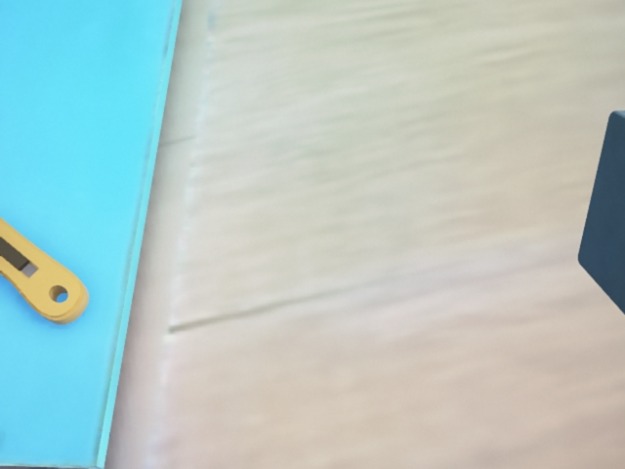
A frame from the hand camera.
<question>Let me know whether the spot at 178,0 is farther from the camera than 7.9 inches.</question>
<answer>yes</answer>
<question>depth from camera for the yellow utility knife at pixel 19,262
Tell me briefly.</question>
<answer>10.7 inches or so.</answer>
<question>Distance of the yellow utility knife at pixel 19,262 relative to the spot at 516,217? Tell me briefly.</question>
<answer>Around 9.5 inches, point to point.</answer>
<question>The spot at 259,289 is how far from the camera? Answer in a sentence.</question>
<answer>Its depth is about 11.9 inches.</answer>
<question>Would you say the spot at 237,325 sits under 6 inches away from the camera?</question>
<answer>no</answer>
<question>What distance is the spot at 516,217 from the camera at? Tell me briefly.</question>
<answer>Somewhere near 12.8 inches.</answer>
